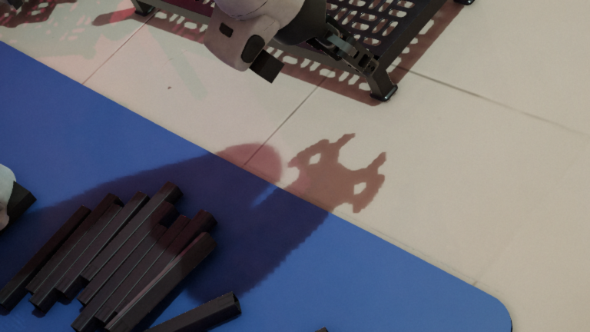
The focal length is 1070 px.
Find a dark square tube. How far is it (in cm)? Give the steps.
Position in the image: (181, 221)
Opposite edges: (99, 322), (188, 218)
Size in the image = sqrt((188 - 99)**2 + (322 - 218)**2) = 137 px
Physical size ~ 17.0 cm
Depth = focal length * physical size / size in the image = 1070 * 17.0 / 137 = 132.8 cm
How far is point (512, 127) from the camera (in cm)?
128.5
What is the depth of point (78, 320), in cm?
131.0
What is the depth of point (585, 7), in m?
1.371
